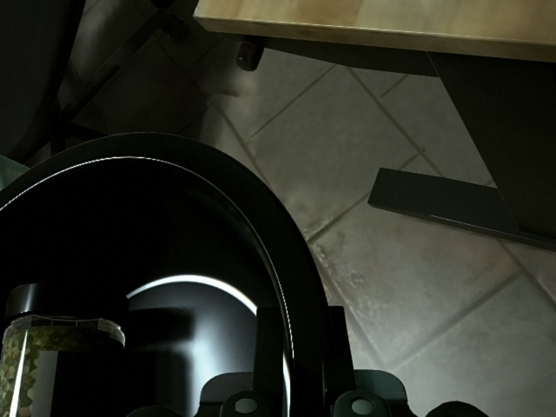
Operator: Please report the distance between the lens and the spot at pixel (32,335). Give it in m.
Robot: Approximately 0.215m.
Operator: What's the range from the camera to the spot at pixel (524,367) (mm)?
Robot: Approximately 1057mm.
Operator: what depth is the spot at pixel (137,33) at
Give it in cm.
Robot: Approximately 162.5cm.
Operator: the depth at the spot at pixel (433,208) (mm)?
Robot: Approximately 1082mm.
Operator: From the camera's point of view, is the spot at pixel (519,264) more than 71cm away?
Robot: Yes.
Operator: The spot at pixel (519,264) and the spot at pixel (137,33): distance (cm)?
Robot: Approximately 108.1cm.
